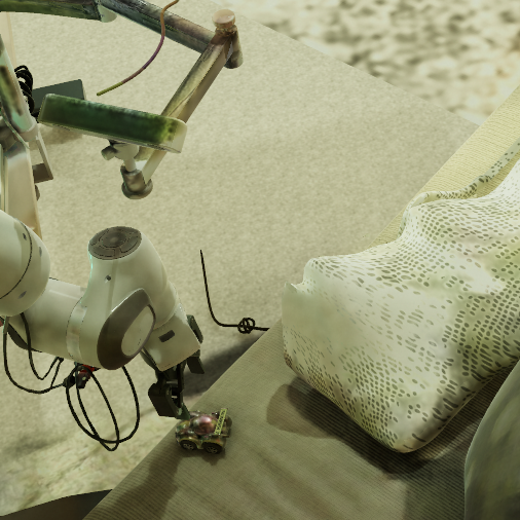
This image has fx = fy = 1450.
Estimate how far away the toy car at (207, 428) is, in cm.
214.7
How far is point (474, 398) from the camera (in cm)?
220.7
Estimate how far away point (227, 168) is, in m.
3.116
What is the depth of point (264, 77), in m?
3.288
